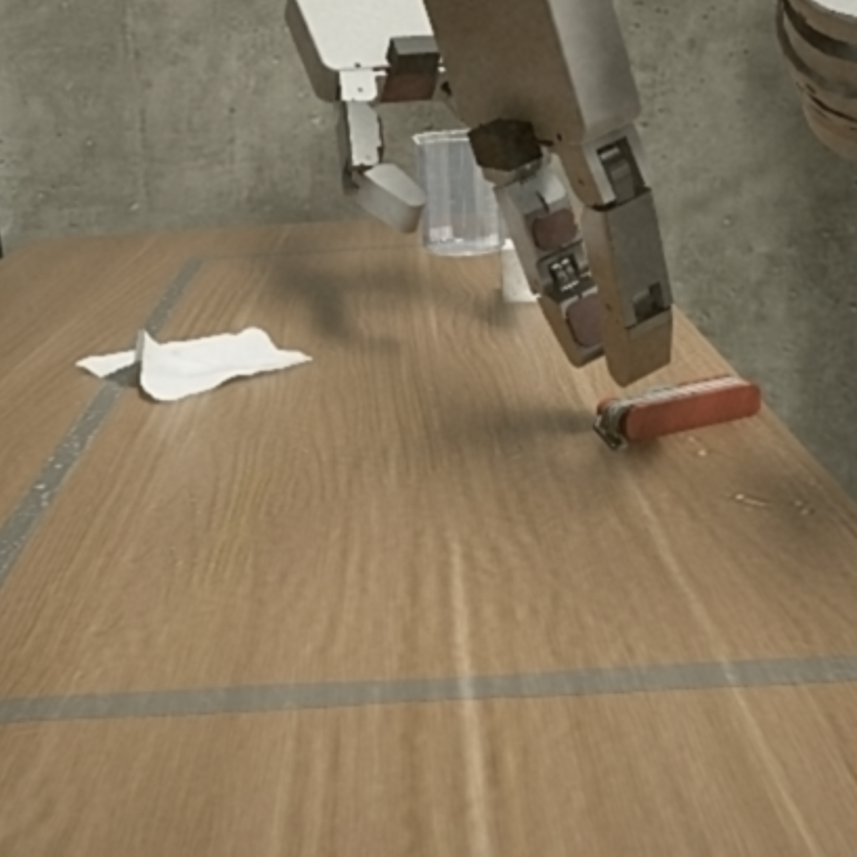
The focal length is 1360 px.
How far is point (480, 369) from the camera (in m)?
1.04
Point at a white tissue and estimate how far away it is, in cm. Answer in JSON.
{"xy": [158, 361], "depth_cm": 103.4}
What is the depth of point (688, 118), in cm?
178.2
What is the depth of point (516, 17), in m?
0.75
